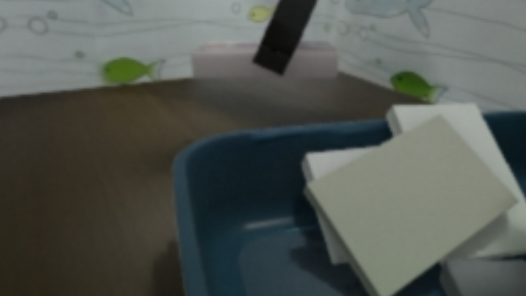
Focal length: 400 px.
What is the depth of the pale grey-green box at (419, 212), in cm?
23.8
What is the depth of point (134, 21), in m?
0.583
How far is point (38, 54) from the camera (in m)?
0.530
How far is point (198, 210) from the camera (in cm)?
25.0
